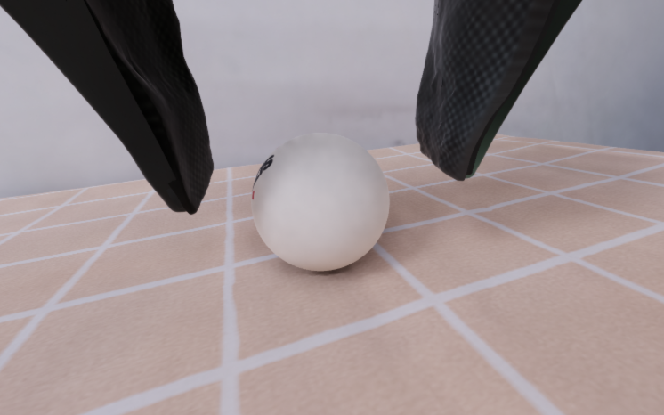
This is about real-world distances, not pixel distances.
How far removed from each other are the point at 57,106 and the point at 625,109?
56.9cm

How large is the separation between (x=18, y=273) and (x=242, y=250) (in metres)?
0.077

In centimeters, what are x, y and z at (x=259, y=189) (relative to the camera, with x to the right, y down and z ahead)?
(-1.8, -0.5, 7.2)

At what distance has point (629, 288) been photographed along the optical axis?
69mm

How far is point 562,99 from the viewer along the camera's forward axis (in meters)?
0.310

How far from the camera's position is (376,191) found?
0.071 m

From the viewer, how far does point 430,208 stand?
125mm

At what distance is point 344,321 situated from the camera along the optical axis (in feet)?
0.215

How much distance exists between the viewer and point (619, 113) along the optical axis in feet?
1.124

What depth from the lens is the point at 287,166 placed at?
0.068 meters

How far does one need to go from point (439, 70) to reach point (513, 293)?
0.191ft

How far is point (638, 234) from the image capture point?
9.2cm

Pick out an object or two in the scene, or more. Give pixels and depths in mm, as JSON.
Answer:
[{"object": "white table tennis ball", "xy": [346, 205], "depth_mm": 65}]

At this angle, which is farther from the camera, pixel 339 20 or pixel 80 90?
pixel 339 20

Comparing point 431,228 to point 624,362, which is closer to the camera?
point 624,362

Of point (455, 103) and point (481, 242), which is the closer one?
point (455, 103)

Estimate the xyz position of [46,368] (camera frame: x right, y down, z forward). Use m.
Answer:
(-0.060, 0.034, 0.060)

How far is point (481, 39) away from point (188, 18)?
214mm
